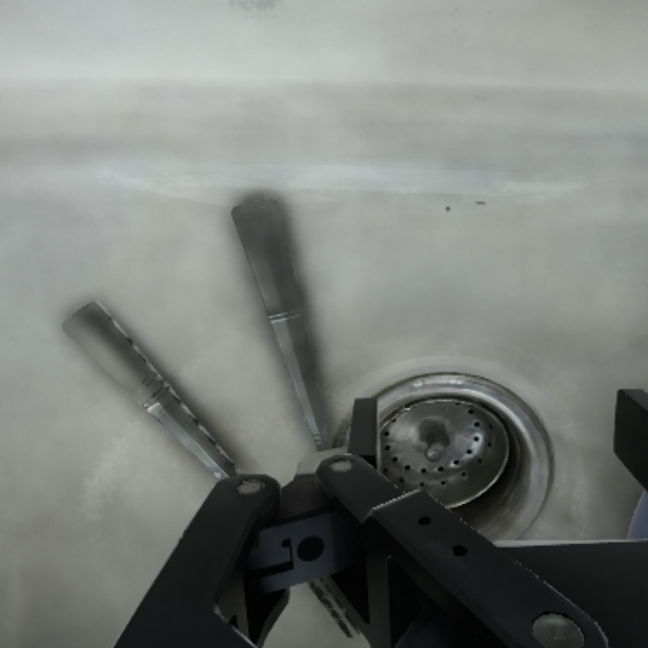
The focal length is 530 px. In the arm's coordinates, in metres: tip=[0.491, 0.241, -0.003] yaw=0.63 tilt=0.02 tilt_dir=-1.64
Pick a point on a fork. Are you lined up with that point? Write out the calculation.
Fork: at (263, 259)
Spot straight below the gripper: (455, 337)
Offset right in the picture ≈ -0.085 m
Offset up in the picture ≈ 0.042 m
Picture right, in the arm's axes = (cos(yaw), sin(yaw)) = (cos(0.63), sin(0.63)) = (0.808, 0.589)
Picture up, in the arm's axes = (-sin(yaw), cos(yaw)) = (-0.589, 0.808)
Move = offset right * picture right + offset up * picture up = -0.085 * (0.808, 0.589) + 0.042 * (-0.589, 0.808) = (-0.093, -0.016) m
New position = tip + move = (0.491, 0.241) + (-0.093, -0.016) = (0.398, 0.225) m
Length of the move = sqrt((-0.093)^2 + (-0.016)^2) = 0.094 m
Lined up (within 0.02 m)? 0.094 >= 0.02, so no
